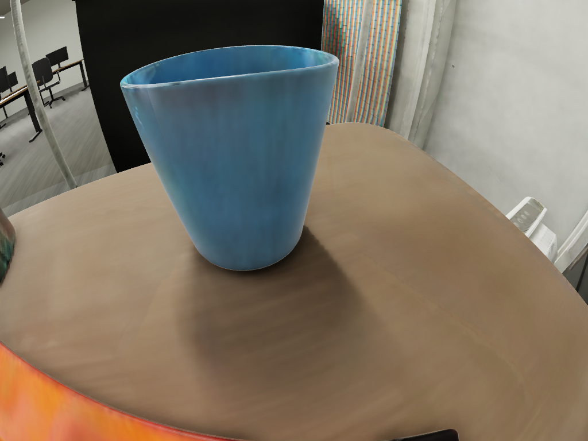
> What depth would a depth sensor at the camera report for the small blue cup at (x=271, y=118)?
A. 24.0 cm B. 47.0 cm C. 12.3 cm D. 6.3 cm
D
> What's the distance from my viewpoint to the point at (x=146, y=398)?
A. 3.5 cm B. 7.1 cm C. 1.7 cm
B
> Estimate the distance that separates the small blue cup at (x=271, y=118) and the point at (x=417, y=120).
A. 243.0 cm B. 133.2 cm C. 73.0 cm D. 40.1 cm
B
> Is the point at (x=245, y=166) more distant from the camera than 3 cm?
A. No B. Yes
B
